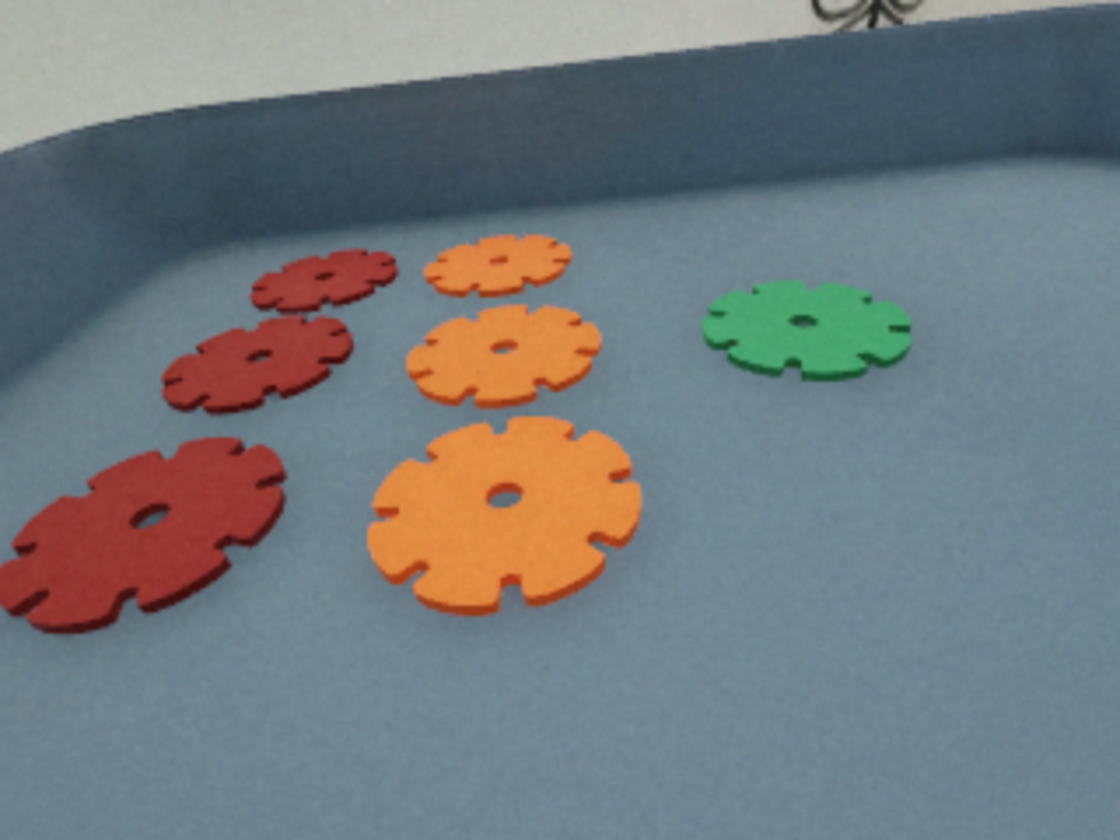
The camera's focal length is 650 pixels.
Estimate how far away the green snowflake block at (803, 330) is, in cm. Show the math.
Physical size ≈ 3.2 cm
Opposite edges: (704, 322), (909, 339)
Apparent size = √((909 - 704)² + (339 - 322)²) = 206 px
Depth = focal length × physical size / apparent size = 650 × 3.2 / 206 = 10.1 cm
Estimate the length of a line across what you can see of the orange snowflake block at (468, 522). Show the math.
Physical size ≈ 3.3 cm
Opposite edges: (368, 541), (639, 490)
Apparent size = √((639 - 368)² + (541 - 490)²) = 276 px
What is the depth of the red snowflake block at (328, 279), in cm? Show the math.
Physical size ≈ 3.3 cm
Opposite edges: (248, 296), (398, 266)
Apparent size = √((398 - 248)² + (296 - 266)²) = 153 px
Depth = focal length × physical size / apparent size = 650 × 3.3 / 153 = 14.0 cm
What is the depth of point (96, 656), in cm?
6.8
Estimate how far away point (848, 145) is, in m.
0.18
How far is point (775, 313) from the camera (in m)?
0.11
